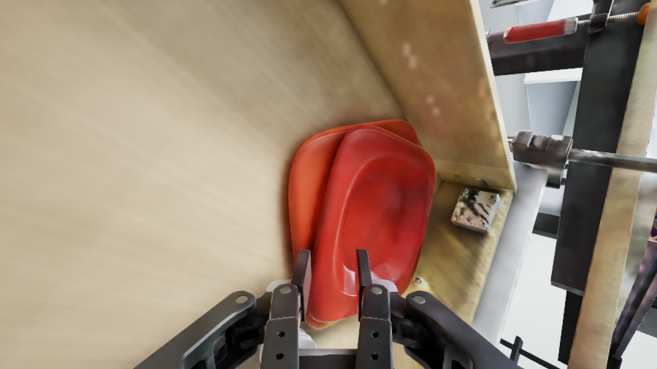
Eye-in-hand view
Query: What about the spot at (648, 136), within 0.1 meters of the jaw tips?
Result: no
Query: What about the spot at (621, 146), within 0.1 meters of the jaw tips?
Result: no
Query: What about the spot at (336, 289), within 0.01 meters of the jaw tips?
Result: no
